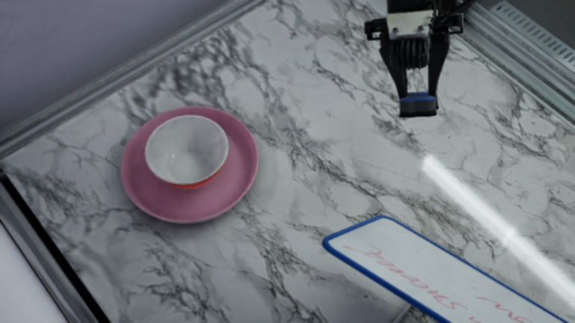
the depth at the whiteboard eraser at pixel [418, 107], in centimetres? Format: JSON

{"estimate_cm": 79.2}

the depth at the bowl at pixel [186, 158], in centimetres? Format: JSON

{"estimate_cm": 109.8}

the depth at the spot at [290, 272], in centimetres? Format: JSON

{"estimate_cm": 100.9}

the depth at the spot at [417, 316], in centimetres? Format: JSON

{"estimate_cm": 97.0}

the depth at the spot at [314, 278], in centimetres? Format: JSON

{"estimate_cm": 100.4}

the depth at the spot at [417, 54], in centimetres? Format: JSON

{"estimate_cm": 71.3}

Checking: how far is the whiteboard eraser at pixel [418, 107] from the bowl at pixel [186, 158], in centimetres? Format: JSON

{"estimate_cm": 42.5}

